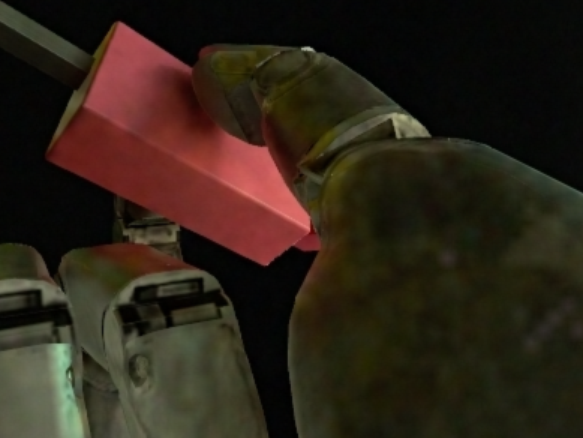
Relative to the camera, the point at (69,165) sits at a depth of 112 mm.
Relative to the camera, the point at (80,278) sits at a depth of 84 mm.
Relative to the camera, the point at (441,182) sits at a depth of 63 mm.
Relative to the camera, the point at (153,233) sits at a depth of 142 mm.
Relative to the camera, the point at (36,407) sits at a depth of 50 mm.
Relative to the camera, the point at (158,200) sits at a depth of 119 mm.
